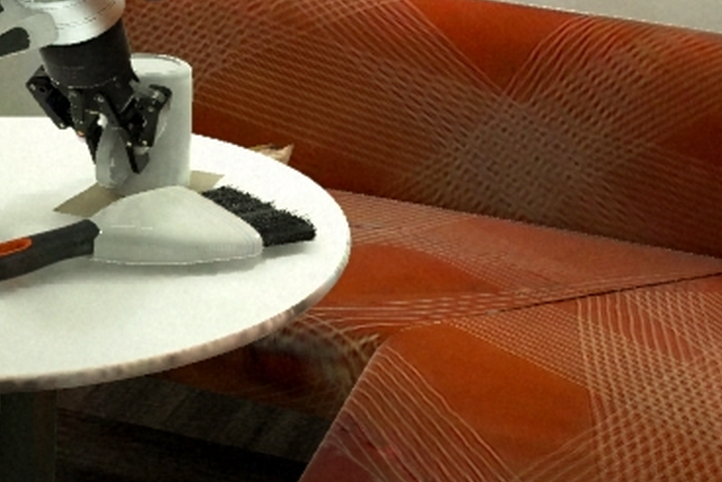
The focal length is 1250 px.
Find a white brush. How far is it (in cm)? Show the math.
Pixel: (167, 210)
Edge pixels: (6, 241), (291, 214)
Size in the image = √((291 − 6)² + (241 − 214)²) = 286 px
Real size ≈ 25.2 cm
Depth = focal length × real size / size in the image = 1250 × 25.2 / 286 = 110.1 cm
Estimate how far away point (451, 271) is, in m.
1.803
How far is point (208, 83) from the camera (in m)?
2.136
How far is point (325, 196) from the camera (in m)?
1.271
